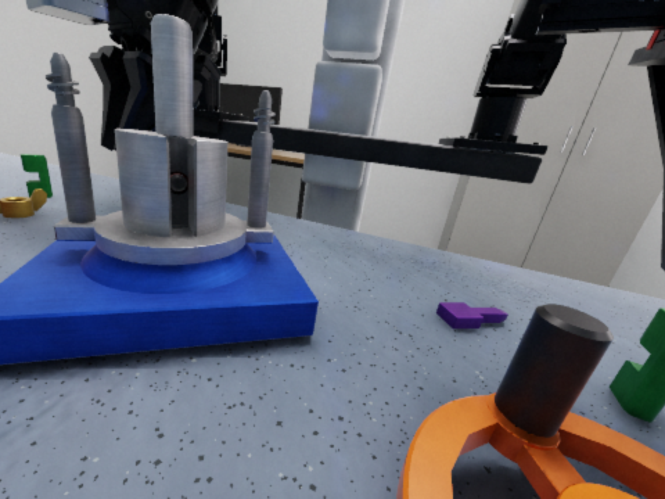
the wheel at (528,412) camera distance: 9 cm.
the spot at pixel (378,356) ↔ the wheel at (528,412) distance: 7 cm.
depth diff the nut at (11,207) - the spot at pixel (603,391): 6 cm.
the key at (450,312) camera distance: 19 cm.
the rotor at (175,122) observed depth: 13 cm.
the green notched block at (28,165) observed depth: 28 cm.
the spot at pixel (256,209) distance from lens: 17 cm.
